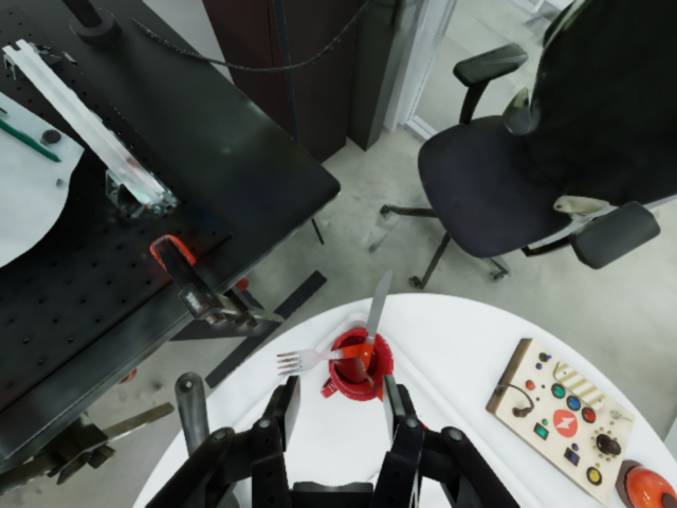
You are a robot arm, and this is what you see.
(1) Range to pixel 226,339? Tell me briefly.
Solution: About 110.6 cm from the camera.
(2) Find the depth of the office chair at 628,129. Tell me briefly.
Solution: Around 59.3 cm.
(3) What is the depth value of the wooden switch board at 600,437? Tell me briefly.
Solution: 36.0 cm or so.
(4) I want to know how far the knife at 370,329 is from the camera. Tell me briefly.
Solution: The camera is 34.3 cm from the knife at 370,329.
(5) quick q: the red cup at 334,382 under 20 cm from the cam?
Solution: no
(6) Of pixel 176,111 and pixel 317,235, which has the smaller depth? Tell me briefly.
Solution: Pixel 176,111 is closer.
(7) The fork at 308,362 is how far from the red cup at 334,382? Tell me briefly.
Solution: About 5.2 cm, straight-line.
